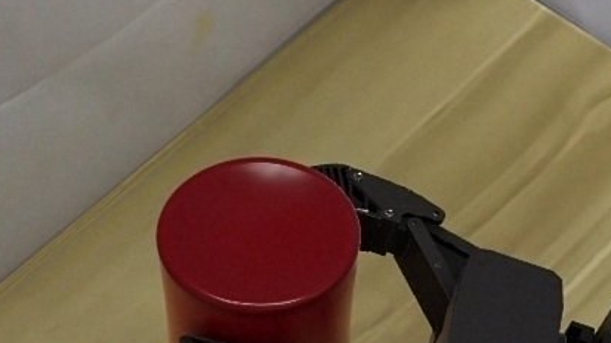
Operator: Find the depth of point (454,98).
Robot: 100.6 centimeters
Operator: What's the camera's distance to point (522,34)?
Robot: 103.9 centimeters
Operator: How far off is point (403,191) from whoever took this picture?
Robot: 73.8 centimeters
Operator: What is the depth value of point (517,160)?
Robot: 97.7 centimeters
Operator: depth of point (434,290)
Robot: 71.6 centimeters
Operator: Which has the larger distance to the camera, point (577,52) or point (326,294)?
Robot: point (577,52)
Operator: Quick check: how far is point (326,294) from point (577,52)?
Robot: 43.2 centimeters
